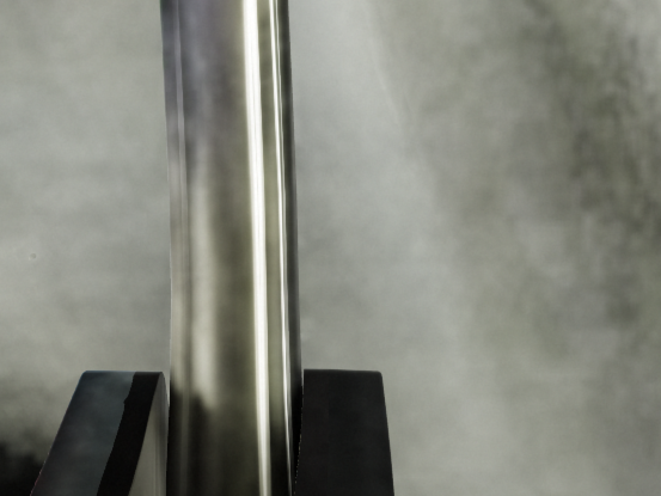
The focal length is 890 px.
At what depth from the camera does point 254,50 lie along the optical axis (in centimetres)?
7.6

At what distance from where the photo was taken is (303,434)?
2.84 inches

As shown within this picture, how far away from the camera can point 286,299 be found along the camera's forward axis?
0.253ft

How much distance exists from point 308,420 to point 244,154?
23 millimetres

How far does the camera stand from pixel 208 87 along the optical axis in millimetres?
76

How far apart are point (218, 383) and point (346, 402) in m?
0.011

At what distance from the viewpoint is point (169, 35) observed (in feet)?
0.251

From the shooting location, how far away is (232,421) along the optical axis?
0.254ft

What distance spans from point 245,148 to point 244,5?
0.012 metres

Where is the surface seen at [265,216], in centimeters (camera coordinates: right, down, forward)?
(-0.6, -0.3, 7.7)

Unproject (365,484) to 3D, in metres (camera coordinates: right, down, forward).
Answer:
(0.003, 0.018, 0.067)

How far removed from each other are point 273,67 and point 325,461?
33mm

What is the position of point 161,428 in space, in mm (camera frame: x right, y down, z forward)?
(-15, 16, 79)

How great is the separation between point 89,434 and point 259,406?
0.047ft

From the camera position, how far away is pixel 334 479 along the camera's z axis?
2.66 inches

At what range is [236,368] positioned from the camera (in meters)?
0.077

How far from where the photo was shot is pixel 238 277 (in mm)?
77
